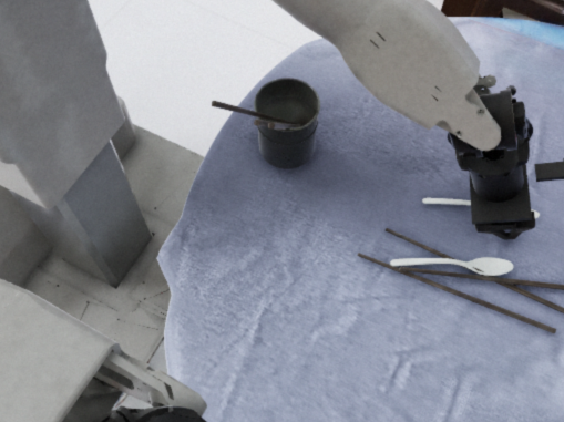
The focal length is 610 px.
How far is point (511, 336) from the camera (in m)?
0.721
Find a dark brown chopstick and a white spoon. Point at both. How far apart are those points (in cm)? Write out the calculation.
Dark brown chopstick: pixel (371, 259), depth ~ 76.0 cm
White spoon: pixel (498, 266), depth ~ 76.1 cm
Gap across the image ~ 15.7 cm
Depth gap = 76.1 - 76.0 = 0.1 cm
Distance = sqrt(gap across the image**2 + depth gap**2) = sqrt(15.7**2 + 0.1**2) = 15.7 cm
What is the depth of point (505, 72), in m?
0.933
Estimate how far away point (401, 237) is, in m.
0.778
